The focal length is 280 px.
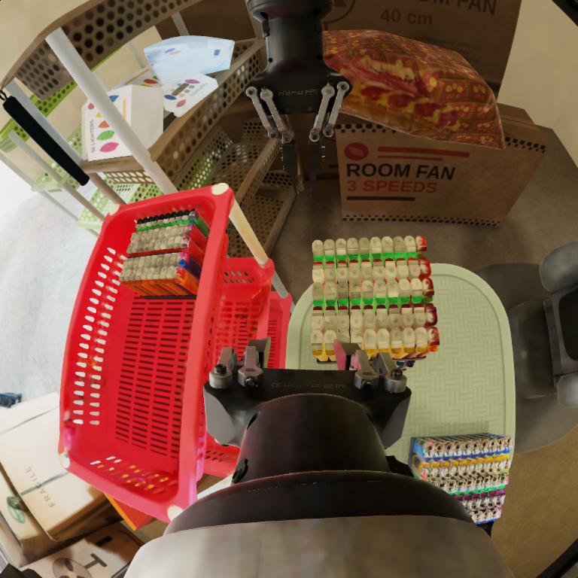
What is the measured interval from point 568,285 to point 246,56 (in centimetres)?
85.0

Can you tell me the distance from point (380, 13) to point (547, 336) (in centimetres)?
93.7

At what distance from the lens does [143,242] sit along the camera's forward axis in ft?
1.339

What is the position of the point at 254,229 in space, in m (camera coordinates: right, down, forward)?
(-0.141, -0.243, 1.137)

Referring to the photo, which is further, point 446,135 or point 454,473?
point 446,135

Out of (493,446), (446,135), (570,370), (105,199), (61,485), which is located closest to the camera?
(493,446)

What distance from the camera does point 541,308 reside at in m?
0.494

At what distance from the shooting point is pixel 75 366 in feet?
1.212

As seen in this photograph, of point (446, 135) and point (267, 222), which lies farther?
point (267, 222)

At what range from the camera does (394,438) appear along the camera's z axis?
10.7 centimetres

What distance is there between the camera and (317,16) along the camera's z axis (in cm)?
14.8

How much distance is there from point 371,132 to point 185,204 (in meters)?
0.541

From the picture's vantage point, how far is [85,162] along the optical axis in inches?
18.36

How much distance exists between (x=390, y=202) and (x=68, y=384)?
1.044m

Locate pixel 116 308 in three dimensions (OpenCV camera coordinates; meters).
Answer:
(-0.333, 0.037, 0.472)

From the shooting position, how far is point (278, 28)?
0.153 meters

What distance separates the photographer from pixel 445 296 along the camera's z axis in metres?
0.406
